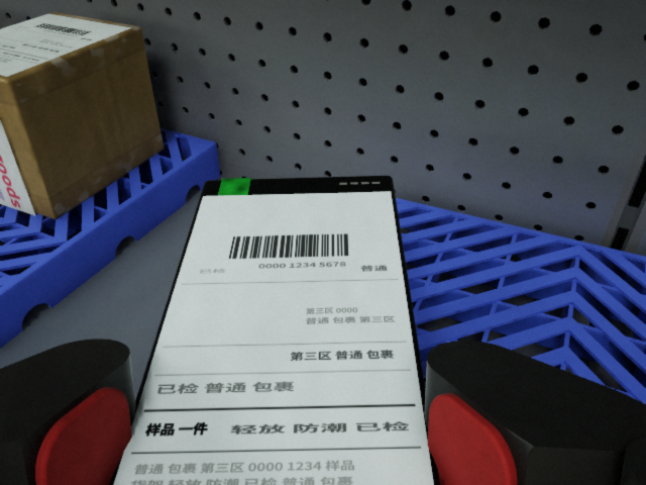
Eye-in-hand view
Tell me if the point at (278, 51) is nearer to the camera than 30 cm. no
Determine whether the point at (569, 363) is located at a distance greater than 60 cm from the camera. no
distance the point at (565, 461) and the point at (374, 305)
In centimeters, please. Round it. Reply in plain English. Around 8 cm, point to point.
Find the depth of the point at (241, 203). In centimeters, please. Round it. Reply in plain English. The point at (241, 203) sits about 23 cm away.
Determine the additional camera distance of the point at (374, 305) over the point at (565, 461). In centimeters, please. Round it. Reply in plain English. Around 7 cm deeper.
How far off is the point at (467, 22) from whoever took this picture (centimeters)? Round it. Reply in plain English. Somewhere near 31 cm.
